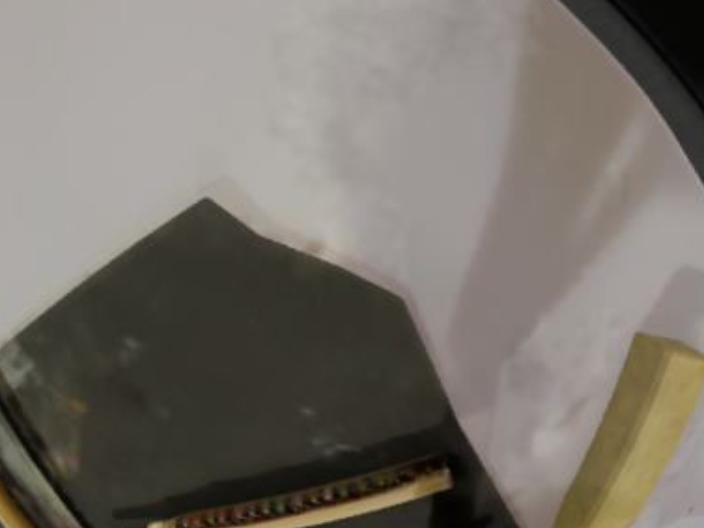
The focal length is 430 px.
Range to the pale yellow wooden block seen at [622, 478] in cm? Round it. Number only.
12
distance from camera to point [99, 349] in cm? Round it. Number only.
12
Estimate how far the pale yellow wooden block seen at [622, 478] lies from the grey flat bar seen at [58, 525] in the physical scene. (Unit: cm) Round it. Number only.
22
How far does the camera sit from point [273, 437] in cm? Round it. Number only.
13
